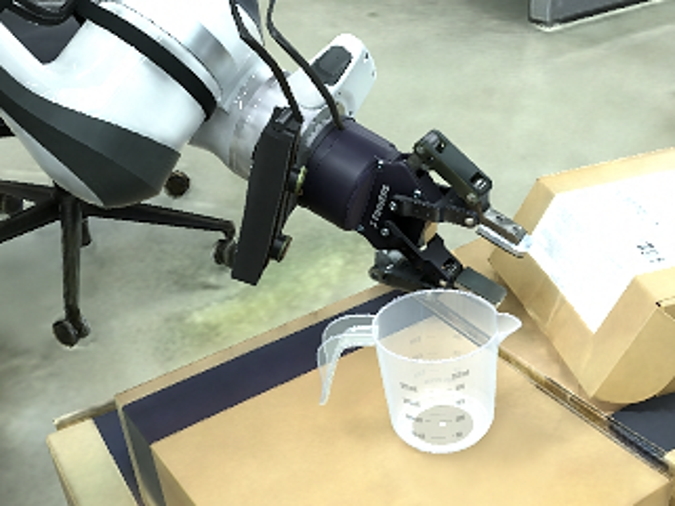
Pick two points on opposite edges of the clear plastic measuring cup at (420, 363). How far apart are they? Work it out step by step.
Physical size ~ 11.7 cm
Endpoints: (324, 335), (496, 386)
Size in the image = sqrt((496 - 324)**2 + (386 - 335)**2) = 179 px
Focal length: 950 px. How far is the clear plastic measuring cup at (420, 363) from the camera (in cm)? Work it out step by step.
Distance = focal length * physical size / size in the image = 950 * 11.7 / 179 = 62.1 cm
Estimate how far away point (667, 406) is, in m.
0.653
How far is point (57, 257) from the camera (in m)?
2.230
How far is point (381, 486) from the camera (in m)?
0.600
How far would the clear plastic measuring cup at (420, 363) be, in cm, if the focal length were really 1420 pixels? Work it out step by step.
Distance = focal length * physical size / size in the image = 1420 * 11.7 / 179 = 92.8 cm
